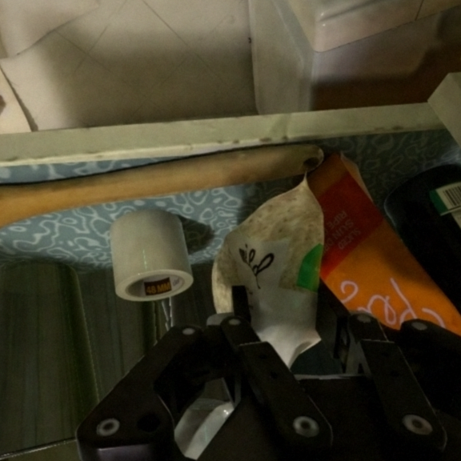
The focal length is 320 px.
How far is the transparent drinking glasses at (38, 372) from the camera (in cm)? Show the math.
Real size: about 13.4 cm
Opposite edges: (24, 452), (58, 261)
Size in pixels = sqrt((58 - 24)^2 + (452 - 261)^2) = 194 px
Distance from the camera = focal length * real size / size in pixels = 320 * 13.4 / 194 = 22.1 cm
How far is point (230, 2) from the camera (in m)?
0.443
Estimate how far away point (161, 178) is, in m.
0.183
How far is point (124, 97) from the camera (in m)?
0.535
